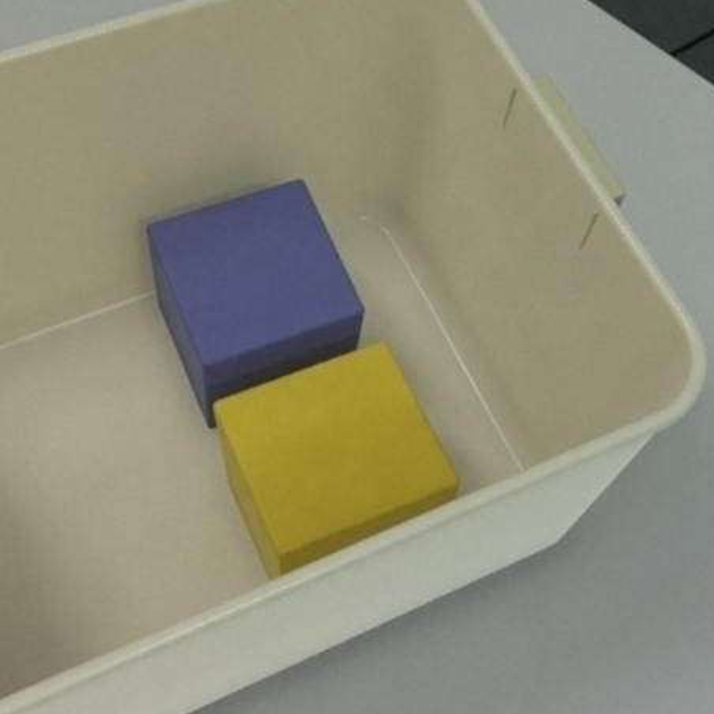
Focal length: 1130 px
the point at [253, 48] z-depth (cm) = 38.0
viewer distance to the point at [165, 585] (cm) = 40.5
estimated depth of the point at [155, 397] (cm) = 43.9
